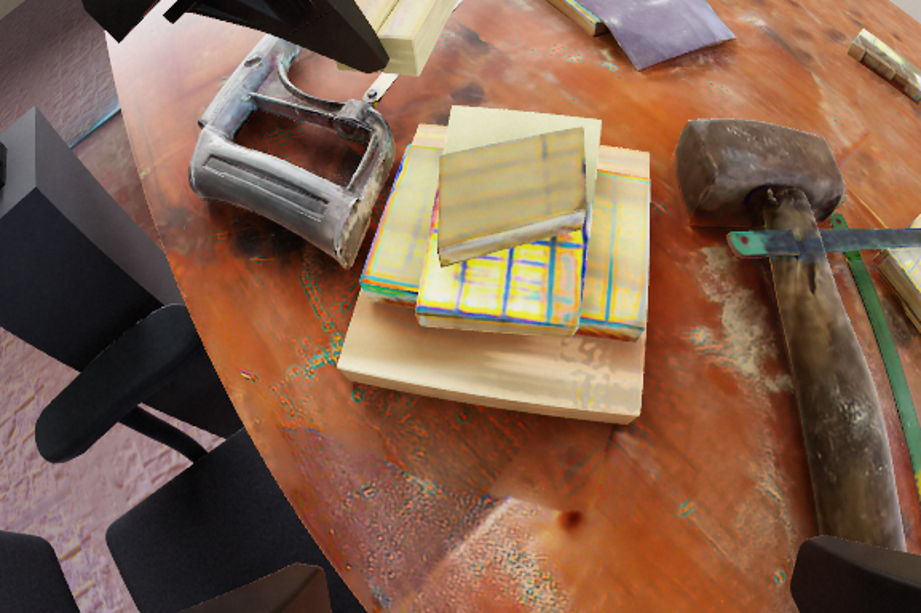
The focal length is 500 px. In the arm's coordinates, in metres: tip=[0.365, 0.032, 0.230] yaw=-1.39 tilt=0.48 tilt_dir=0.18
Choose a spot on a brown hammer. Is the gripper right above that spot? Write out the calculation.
Brown hammer: at (786, 189)
Spot straight below the gripper: (525, 549)
Gap right in the image ≈ 0.129 m
Gap up in the image ≈ 0.149 m
Image right, in the arm's axes = (cos(yaw), sin(yaw)) = (cos(-1.39), sin(-1.39)) = (0.180, -0.984)
Image up, in the arm's axes = (-sin(yaw), cos(yaw)) = (0.984, 0.180)
Move = gap right × image right + gap up × image up = 0.129 × (0.180, -0.984) + 0.149 × (0.984, 0.180) = (0.170, -0.100) m
Goal = tip + move = (0.365, 0.032) + (0.170, -0.100) = (0.535, -0.068) m
Length of the move = √(0.170² + (-0.100)²) = 0.197 m
Lined up (within 0.02 m)? 0.197 ≥ 0.02, so no
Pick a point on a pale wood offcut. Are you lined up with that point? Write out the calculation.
Pale wood offcut: at (503, 185)
Spot straight below the gripper: (525, 549)
Gap right in the image ≈ -0.009 m
Gap up in the image ≈ 0.129 m
Image right, in the arm's axes = (cos(yaw), sin(yaw)) = (cos(-1.39), sin(-1.39)) = (0.180, -0.984)
Image up, in the arm's axes = (-sin(yaw), cos(yaw)) = (0.984, 0.180)
Move = gap right × image right + gap up × image up = -0.009 × (0.180, -0.984) + 0.129 × (0.984, 0.180) = (0.125, 0.032) m
Goal = tip + move = (0.365, 0.032) + (0.125, 0.032) = (0.490, 0.064) m
Length of the move = √(0.125² + 0.032²) = 0.129 m
Lined up (within 0.02 m)? 0.129 ≥ 0.02, so no
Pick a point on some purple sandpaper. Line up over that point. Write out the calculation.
Purple sandpaper: at (661, 19)
Spot straight below the gripper: (525, 549)
Gap right in the image ≈ 0.107 m
Gap up in the image ≈ 0.320 m
Image right, in the arm's axes = (cos(yaw), sin(yaw)) = (cos(-1.39), sin(-1.39)) = (0.180, -0.984)
Image up, in the arm's axes = (-sin(yaw), cos(yaw)) = (0.984, 0.180)
Move = gap right × image right + gap up × image up = 0.107 × (0.180, -0.984) + 0.320 × (0.984, 0.180) = (0.334, -0.048) m
Goal = tip + move = (0.365, 0.032) + (0.334, -0.048) = (0.699, -0.016) m
Length of the move = √(0.334² + (-0.048)²) = 0.337 m
Lined up already (within 0.02 m)? 0.337 ≥ 0.02, so no
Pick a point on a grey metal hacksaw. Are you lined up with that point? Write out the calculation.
Grey metal hacksaw: at (230, 168)
Spot straight below the gripper: (525, 549)
Gap right in the image ≈ -0.153 m
Gap up in the image ≈ 0.172 m
Image right, in the arm's axes = (cos(yaw), sin(yaw)) = (cos(-1.39), sin(-1.39)) = (0.180, -0.984)
Image up, in the arm's axes = (-sin(yaw), cos(yaw)) = (0.984, 0.180)
Move = gap right × image right + gap up × image up = -0.153 × (0.180, -0.984) + 0.172 × (0.984, 0.180) = (0.142, 0.182) m
Goal = tip + move = (0.365, 0.032) + (0.142, 0.182) = (0.507, 0.214) m
Length of the move = √(0.142² + 0.182²) = 0.231 m
Lined up (within 0.02 m)? 0.231 ≥ 0.02, so no
